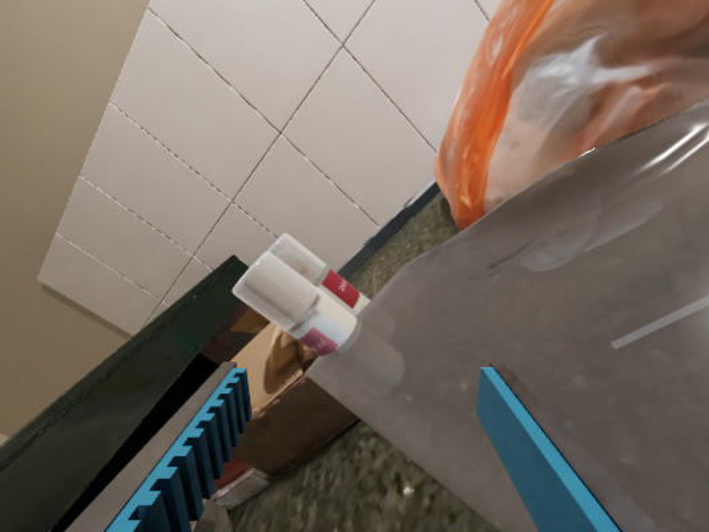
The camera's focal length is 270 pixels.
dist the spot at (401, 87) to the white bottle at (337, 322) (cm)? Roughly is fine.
49 cm

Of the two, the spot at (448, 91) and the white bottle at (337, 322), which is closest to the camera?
the white bottle at (337, 322)

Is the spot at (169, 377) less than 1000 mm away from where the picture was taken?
yep

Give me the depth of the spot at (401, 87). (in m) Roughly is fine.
0.51 m

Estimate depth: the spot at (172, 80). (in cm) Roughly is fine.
54 cm

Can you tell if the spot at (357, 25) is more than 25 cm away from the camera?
yep

